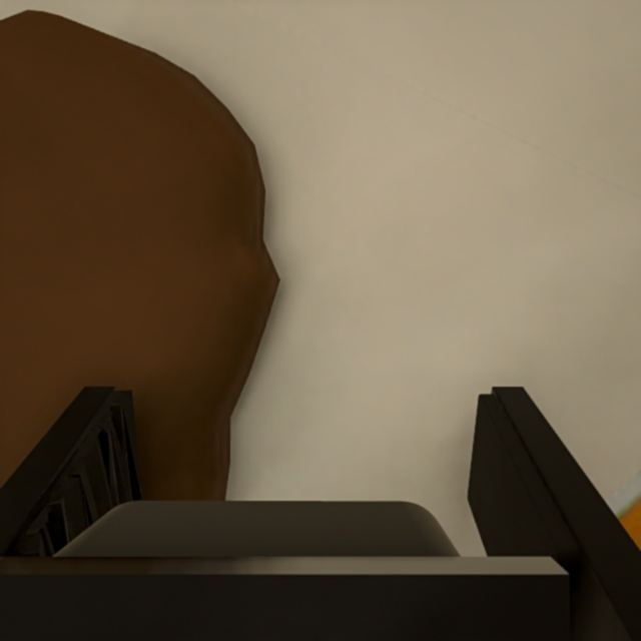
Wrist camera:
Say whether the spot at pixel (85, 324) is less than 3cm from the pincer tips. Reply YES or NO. NO.
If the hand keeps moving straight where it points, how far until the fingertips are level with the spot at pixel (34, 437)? 0.9cm.
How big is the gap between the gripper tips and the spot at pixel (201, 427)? 3.4cm.
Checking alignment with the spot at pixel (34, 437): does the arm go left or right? Left.
